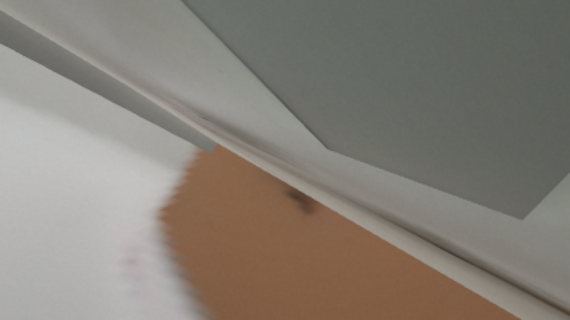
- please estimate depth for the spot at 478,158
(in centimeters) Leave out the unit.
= 5
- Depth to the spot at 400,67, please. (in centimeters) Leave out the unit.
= 4
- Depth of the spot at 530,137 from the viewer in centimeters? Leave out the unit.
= 4
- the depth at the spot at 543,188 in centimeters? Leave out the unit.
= 5
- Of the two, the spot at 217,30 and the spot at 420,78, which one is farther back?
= spot at 217,30
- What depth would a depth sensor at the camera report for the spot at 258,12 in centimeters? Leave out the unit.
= 5
